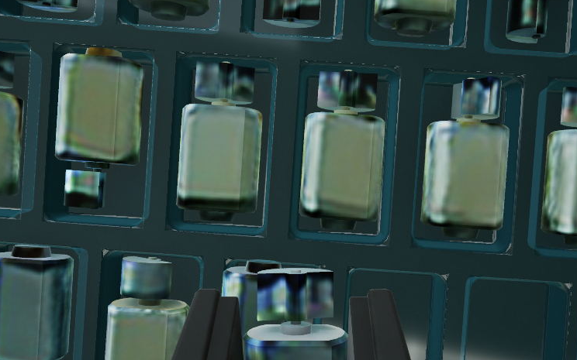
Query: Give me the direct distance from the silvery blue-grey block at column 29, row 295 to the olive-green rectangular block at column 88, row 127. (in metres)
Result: ~0.043 meters
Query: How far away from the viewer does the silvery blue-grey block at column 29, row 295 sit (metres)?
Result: ~0.146 meters
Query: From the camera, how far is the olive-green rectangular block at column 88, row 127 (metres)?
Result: ~0.146 meters
